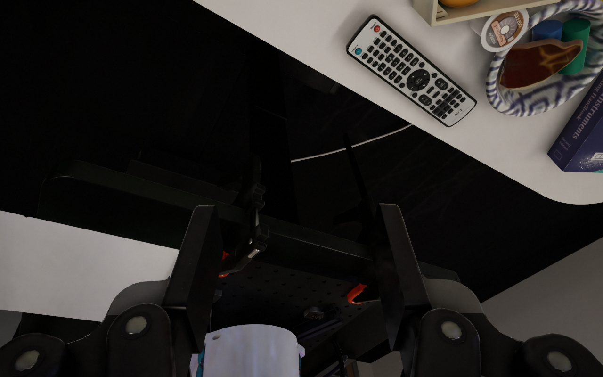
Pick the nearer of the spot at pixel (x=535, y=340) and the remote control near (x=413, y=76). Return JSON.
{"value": "spot at pixel (x=535, y=340)"}
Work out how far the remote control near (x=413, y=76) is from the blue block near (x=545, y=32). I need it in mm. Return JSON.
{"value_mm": 156}
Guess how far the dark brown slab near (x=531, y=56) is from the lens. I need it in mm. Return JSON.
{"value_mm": 431}
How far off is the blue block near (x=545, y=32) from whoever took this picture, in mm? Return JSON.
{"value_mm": 417}
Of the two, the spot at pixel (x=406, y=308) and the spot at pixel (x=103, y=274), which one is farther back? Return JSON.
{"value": "spot at pixel (x=103, y=274)"}
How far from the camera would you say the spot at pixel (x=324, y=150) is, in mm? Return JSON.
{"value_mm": 1499}
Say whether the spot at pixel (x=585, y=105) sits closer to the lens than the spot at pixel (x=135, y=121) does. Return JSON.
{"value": true}
